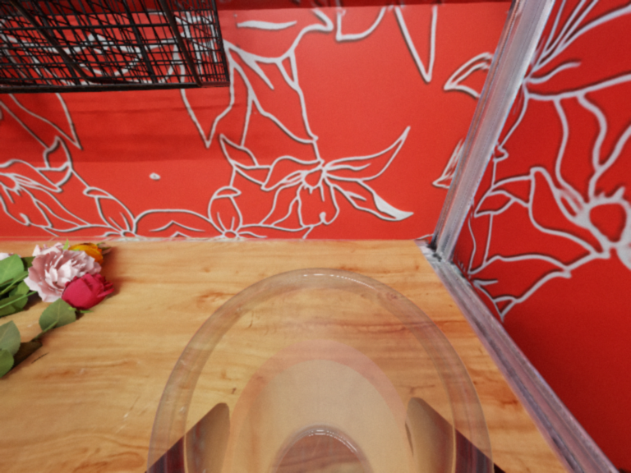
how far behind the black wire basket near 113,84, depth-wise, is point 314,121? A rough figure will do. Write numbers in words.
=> six inches
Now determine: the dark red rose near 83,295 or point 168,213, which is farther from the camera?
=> point 168,213
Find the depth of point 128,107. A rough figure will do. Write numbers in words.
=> fourteen inches
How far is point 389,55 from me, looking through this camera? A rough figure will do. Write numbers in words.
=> twelve inches
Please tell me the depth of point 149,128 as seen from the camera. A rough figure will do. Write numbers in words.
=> fourteen inches
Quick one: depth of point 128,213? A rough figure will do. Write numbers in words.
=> eighteen inches
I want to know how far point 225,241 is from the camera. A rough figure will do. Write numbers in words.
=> eighteen inches
